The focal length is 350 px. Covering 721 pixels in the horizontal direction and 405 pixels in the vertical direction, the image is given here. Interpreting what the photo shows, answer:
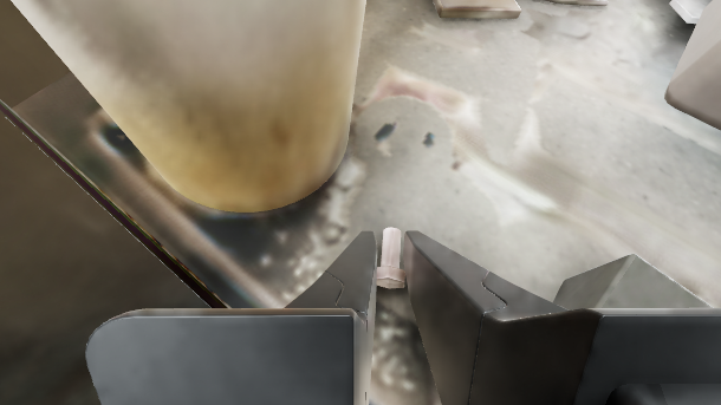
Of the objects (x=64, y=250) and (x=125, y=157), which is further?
(x=64, y=250)

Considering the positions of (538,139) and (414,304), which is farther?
(538,139)

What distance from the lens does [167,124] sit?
7.5cm

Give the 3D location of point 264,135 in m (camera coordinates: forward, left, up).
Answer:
(0.083, 0.024, 0.017)

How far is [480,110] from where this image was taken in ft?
0.487

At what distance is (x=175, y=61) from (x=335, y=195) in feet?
0.244

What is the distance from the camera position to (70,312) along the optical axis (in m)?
0.372

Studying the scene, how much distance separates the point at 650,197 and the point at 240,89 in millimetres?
150

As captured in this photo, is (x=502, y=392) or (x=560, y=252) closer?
(x=502, y=392)

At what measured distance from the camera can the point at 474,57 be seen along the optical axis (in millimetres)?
162

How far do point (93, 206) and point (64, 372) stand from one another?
0.287m

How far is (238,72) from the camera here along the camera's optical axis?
0.209ft

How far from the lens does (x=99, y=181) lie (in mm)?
121

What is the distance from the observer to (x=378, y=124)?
0.141 meters

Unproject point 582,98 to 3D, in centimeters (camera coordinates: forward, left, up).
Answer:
(15.5, -9.6, 4.6)

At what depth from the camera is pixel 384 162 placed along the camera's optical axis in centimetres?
13.4

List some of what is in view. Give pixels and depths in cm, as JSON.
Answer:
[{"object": "bolt", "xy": [390, 239], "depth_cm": 11.1}, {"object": "small metal plate", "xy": [484, 2], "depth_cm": 17.1}]

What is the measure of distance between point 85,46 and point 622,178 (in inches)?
6.69
